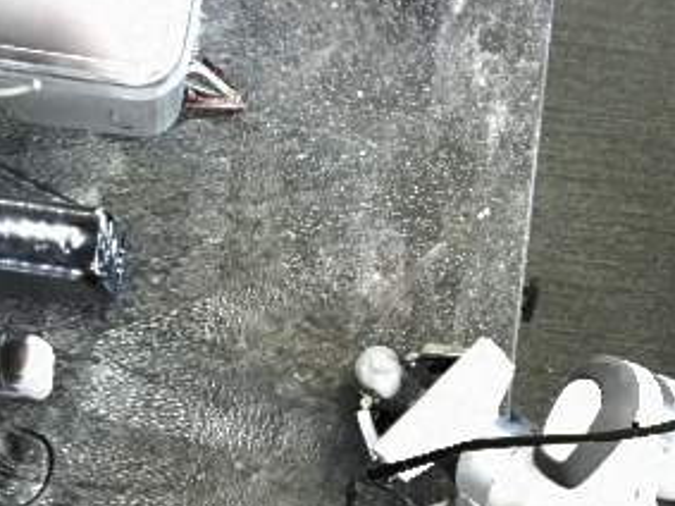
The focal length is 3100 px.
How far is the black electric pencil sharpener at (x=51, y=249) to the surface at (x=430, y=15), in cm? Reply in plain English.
The distance of the black electric pencil sharpener at (x=51, y=249) from the surface at (x=430, y=15) is about 42 cm.
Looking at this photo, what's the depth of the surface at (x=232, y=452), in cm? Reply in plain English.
Relative to the camera, the surface at (x=232, y=452) sits at a depth of 274 cm.
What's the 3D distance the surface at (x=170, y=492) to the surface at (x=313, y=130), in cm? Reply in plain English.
The distance separating the surface at (x=170, y=492) and the surface at (x=313, y=130) is roughly 36 cm.
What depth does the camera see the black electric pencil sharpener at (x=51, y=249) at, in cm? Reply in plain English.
In camera coordinates, the black electric pencil sharpener at (x=51, y=249) has a depth of 268 cm.
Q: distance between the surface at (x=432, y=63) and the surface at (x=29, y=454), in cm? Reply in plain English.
Going straight from the surface at (x=432, y=63) to the surface at (x=29, y=454) covers 51 cm.
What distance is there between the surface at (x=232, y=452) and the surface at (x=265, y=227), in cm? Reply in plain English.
The estimated distance from the surface at (x=265, y=227) to the surface at (x=232, y=452) is 21 cm.
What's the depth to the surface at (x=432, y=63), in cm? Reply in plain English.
The surface at (x=432, y=63) lies at roughly 283 cm from the camera.
